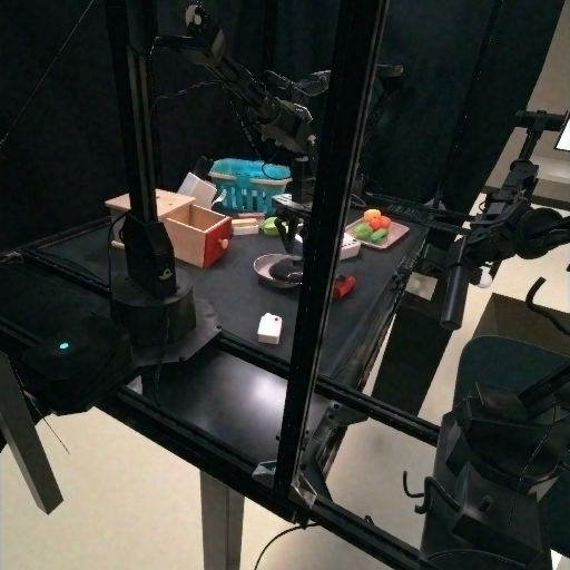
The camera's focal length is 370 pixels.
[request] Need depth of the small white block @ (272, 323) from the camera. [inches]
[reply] around 25.7 inches
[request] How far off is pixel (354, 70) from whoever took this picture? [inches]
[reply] around 7.6 inches
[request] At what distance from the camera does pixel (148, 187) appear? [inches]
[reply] around 19.1 inches
